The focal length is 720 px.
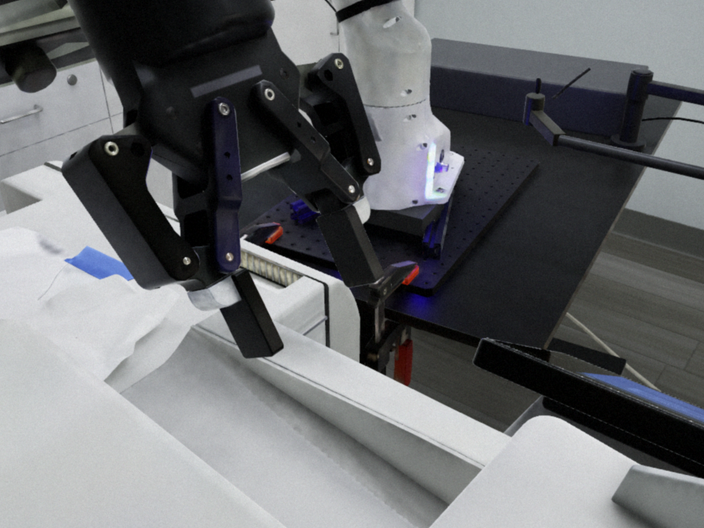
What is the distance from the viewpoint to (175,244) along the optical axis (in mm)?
265

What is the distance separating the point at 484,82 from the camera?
1.423m

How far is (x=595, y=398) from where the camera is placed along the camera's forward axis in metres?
0.324

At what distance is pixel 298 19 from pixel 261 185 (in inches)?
44.12

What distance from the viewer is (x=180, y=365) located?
14.39 inches

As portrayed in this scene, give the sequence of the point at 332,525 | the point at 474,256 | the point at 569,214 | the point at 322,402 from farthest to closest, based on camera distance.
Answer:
the point at 569,214 → the point at 474,256 → the point at 322,402 → the point at 332,525

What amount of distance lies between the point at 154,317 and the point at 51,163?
298 mm

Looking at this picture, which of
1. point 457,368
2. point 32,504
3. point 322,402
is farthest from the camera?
point 457,368

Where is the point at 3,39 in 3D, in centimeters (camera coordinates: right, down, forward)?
(-14.8, -9.5, 30.9)

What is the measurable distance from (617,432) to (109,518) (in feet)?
0.868

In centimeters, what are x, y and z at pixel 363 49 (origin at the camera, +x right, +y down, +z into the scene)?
(1.4, -26.8, 90.3)

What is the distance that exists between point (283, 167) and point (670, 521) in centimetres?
21.0

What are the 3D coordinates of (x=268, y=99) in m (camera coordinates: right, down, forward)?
(-0.035, -0.068, 0.299)

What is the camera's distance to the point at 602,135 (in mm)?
1356

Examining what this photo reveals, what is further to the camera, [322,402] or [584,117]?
[584,117]

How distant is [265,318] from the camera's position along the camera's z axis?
29.0 centimetres

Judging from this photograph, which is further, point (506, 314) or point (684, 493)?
point (506, 314)

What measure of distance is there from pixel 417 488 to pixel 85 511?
0.540ft

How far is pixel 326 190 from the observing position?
1.090ft

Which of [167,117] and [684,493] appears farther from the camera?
[167,117]

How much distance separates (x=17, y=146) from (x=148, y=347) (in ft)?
4.302

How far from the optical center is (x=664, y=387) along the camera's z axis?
6.118 ft

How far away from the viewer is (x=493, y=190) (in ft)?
3.750
